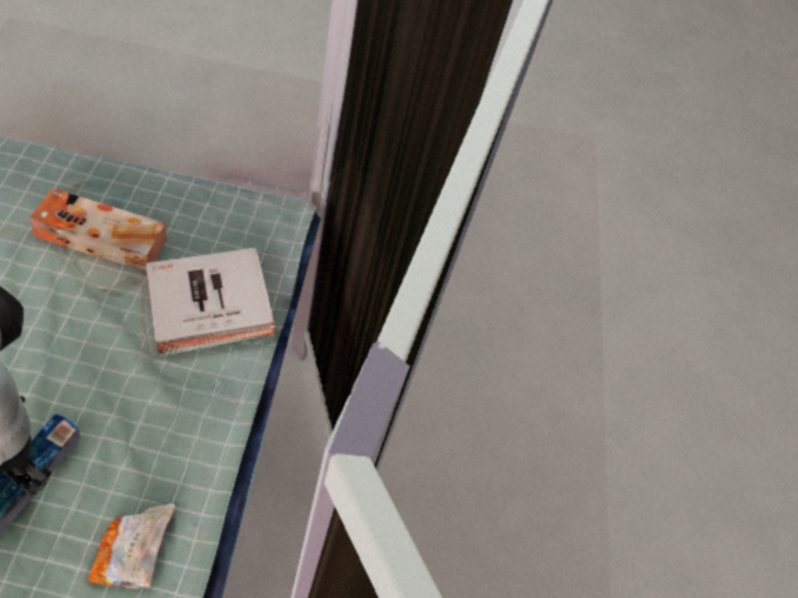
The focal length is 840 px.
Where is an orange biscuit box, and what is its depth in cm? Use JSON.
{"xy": [53, 215], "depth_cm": 150.8}
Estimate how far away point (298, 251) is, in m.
1.600
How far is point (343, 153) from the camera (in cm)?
156.9
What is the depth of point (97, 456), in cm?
130.9
